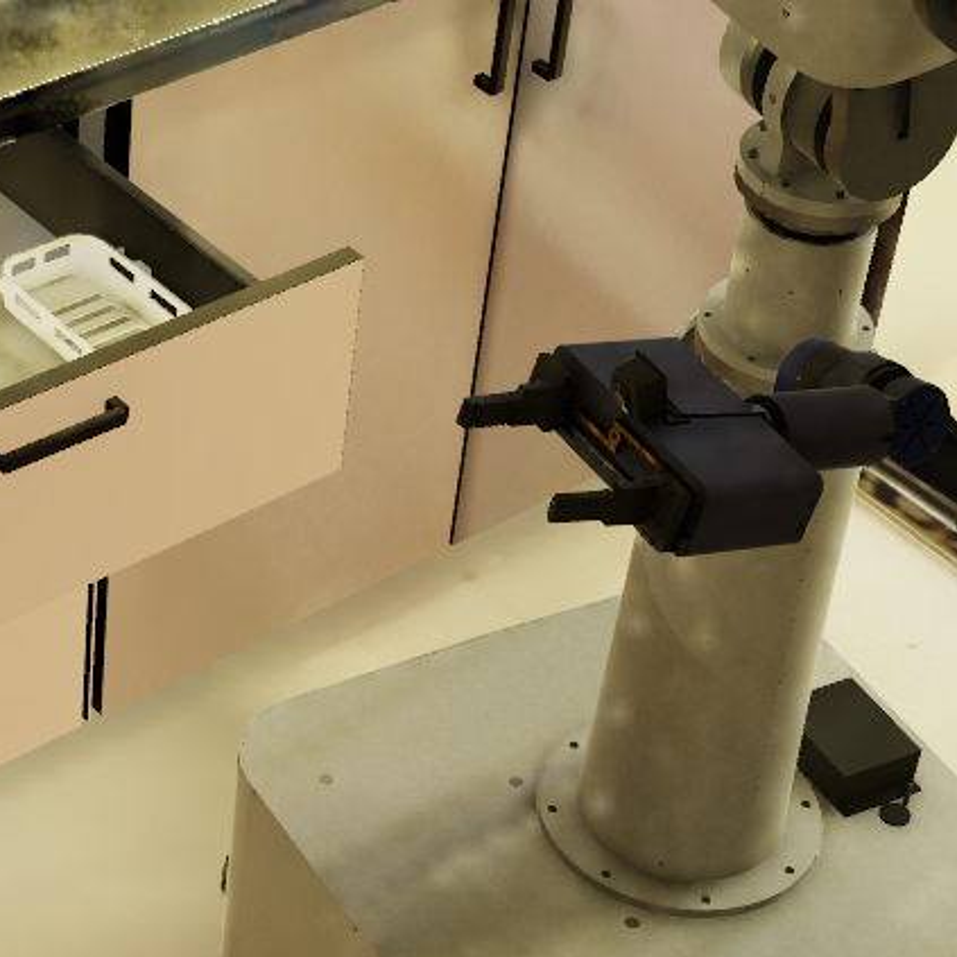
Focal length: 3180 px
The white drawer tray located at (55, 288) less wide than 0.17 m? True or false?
true
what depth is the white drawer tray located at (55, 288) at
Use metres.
2.75 m
